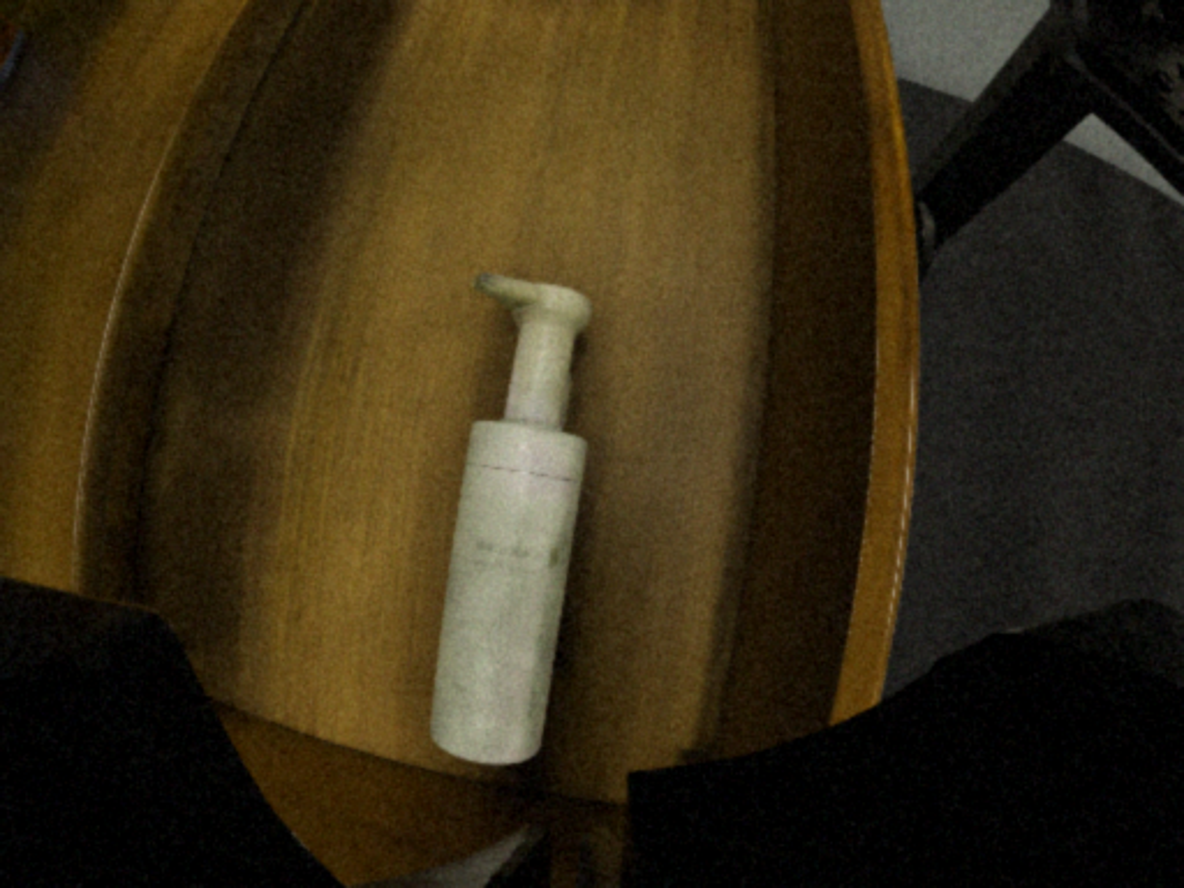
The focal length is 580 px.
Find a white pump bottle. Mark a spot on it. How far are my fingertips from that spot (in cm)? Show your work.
Where the fingertips would meet: pixel (563, 823), depth ≈ 9.7 cm
White pump bottle: pixel (502, 530), depth ≈ 19.5 cm
Forward = object depth - fingertip depth = 19.5 - 9.7 = 9.8 cm
Right of the fingertips ≈ -2.5 cm
Down from the fingertips ≈ -4.6 cm
Total distance = √(forward² + right² + down²) = √(9.8² + (-2.5)² + (-4.6)²) = 11.1 cm
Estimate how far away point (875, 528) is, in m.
0.120
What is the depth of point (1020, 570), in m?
0.717
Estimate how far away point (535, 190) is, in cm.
25.6
